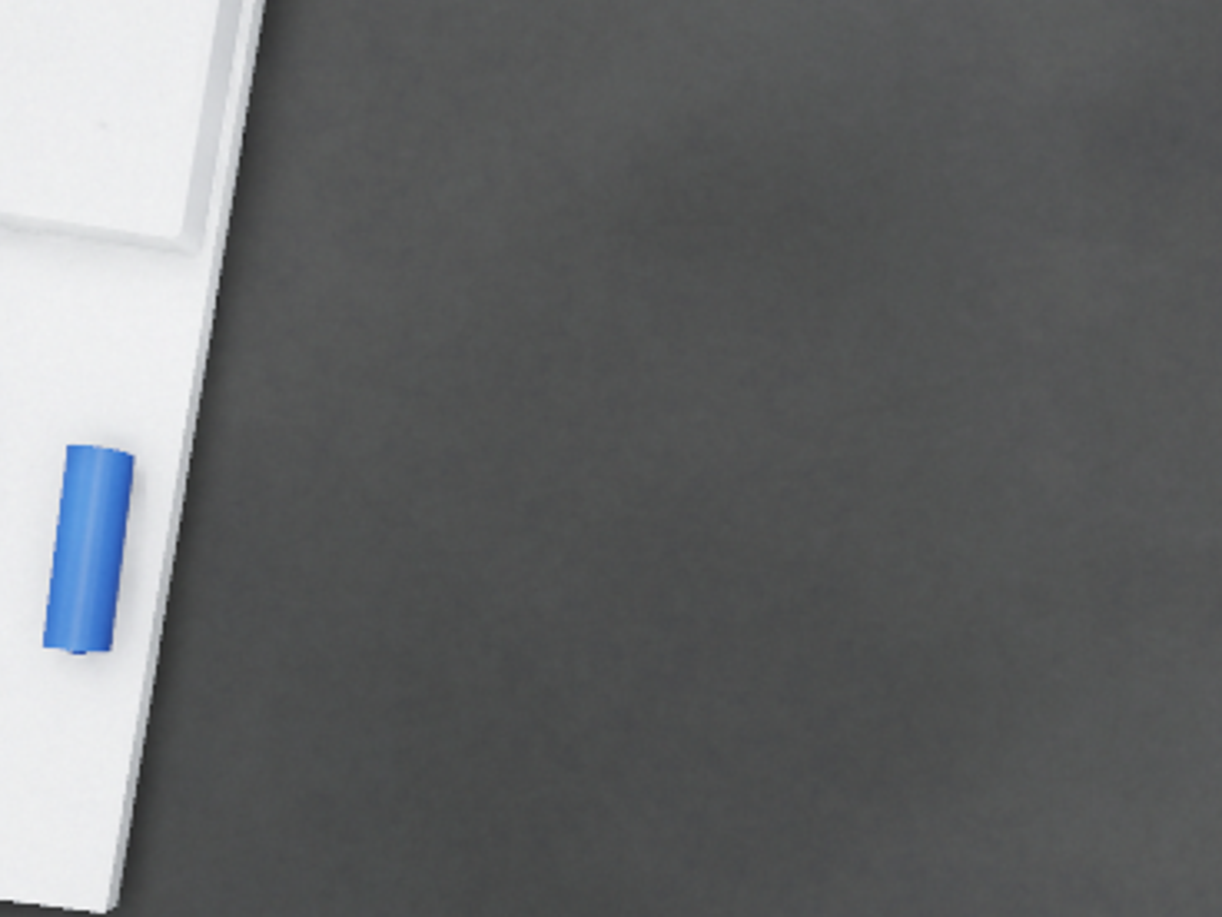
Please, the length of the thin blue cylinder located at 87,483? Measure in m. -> 0.050 metres
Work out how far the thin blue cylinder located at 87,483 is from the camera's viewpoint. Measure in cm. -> 28.5 centimetres
